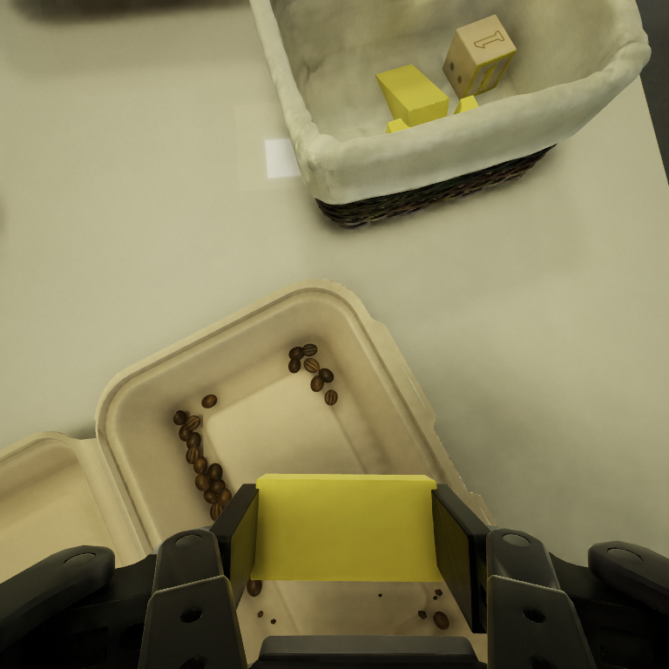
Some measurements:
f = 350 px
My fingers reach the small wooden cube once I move 8.6 cm to the right, 24.5 cm up and 9.3 cm forward.
